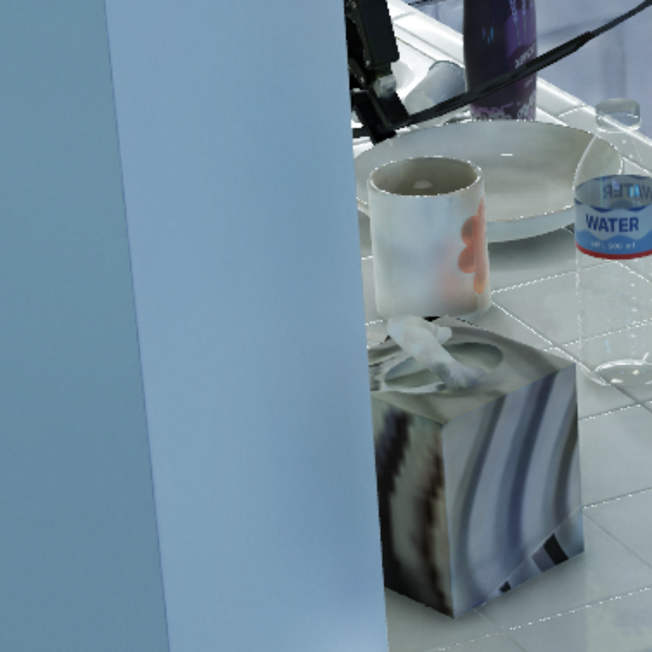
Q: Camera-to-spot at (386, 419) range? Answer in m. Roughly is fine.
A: 1.8 m
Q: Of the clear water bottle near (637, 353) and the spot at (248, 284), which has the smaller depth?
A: the spot at (248, 284)
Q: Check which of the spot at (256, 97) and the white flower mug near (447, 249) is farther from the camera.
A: the white flower mug near (447, 249)
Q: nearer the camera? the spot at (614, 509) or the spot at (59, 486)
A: the spot at (59, 486)
